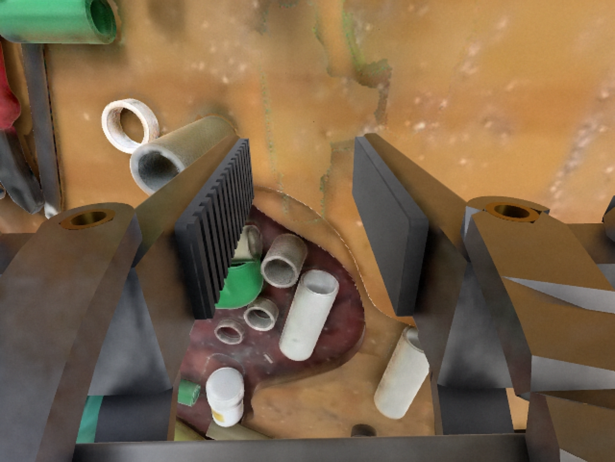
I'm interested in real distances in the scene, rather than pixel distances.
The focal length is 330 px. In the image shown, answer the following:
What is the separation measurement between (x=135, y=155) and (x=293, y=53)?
3.30 inches

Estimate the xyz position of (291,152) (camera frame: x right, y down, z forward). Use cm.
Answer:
(-0.9, -4.2, 17.8)

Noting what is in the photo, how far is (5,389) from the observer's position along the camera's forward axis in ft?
0.066

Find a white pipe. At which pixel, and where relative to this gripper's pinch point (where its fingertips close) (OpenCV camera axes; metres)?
(310, 312), offset (0.004, 0.075, 0.108)

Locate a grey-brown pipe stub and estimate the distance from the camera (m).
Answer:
[281, 266], 0.227 m

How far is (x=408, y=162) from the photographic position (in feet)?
0.254

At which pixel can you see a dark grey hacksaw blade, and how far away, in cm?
(53, 195), 22.4 cm

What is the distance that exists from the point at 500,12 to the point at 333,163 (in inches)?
3.62

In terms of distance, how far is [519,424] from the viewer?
25.5 centimetres

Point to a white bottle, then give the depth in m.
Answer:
[222, 393], 0.287 m

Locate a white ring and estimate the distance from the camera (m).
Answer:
(138, 107), 0.175 m

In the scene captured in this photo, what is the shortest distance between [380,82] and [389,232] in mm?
112

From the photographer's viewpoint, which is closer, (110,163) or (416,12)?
(416,12)

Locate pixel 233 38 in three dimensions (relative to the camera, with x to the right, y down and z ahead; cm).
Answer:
(-3.5, -9.0, 15.6)

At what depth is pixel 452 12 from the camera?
13.4 cm

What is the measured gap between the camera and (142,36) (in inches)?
6.43

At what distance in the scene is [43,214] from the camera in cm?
23.8

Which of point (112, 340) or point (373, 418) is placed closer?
point (112, 340)

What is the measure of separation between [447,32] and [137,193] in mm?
192

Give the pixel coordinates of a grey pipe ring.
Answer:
[267, 306]

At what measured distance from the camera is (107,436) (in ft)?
0.146

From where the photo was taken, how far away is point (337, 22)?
144 mm

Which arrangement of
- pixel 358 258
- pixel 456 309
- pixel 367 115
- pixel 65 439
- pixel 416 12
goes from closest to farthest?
pixel 65 439 < pixel 456 309 < pixel 416 12 < pixel 367 115 < pixel 358 258
